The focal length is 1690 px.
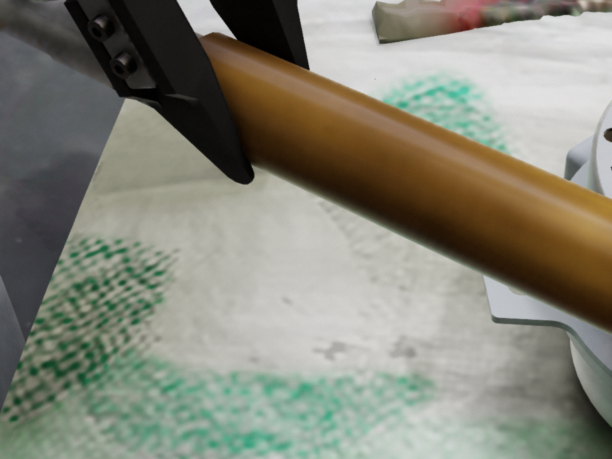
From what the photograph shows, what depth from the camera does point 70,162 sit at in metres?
1.03

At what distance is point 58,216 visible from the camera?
100.1 cm

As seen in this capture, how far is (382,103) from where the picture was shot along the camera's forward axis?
38.4 cm

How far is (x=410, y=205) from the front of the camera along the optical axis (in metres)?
0.37

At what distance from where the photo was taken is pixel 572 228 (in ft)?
1.17

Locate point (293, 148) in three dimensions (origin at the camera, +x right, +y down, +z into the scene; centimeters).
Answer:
(-0.3, -1.8, 38.2)

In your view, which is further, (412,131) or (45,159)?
(45,159)

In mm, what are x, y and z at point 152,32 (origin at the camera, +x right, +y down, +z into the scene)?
(-33, -43, 365)

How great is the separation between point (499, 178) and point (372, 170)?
0.03m

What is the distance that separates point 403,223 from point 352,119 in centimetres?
2.6

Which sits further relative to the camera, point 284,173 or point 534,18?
point 534,18

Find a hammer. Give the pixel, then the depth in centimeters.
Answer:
[520, 207], 36.0 centimeters

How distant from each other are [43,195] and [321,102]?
65.1 cm

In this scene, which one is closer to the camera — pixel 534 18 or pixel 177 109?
pixel 177 109

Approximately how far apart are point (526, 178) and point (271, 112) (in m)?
0.06

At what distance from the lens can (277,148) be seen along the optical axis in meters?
0.39

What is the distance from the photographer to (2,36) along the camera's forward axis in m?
1.10

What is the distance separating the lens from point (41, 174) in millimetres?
1023
